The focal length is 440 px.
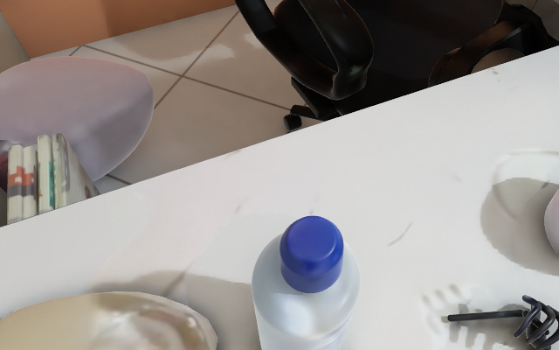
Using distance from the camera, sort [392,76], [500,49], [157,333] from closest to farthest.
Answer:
[157,333] < [500,49] < [392,76]

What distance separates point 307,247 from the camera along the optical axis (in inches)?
5.47

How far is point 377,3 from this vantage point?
93.1 cm

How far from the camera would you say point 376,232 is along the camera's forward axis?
0.858 ft

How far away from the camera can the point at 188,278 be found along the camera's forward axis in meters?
0.250

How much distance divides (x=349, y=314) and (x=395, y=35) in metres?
0.799

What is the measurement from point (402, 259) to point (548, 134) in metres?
0.144

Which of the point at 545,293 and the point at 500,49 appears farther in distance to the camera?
the point at 500,49

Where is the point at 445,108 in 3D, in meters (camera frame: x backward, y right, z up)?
(-0.318, 0.120, 0.048)

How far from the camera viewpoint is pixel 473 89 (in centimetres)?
32.7

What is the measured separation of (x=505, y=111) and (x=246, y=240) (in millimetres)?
204

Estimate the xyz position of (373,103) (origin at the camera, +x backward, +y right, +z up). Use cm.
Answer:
(-75.9, 16.1, 12.2)

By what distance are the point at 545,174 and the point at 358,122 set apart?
0.123 metres

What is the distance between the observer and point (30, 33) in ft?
5.048

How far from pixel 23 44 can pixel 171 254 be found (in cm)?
162.7

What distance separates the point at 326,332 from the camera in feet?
0.517

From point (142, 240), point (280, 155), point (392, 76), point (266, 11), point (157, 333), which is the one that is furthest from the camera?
point (266, 11)

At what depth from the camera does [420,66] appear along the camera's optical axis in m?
0.808

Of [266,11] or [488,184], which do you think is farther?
[266,11]

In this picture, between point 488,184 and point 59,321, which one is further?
point 488,184

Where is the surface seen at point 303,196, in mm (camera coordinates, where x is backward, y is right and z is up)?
(-279, 15, -13)

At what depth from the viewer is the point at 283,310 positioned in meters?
0.153

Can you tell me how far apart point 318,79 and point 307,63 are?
0.242 feet
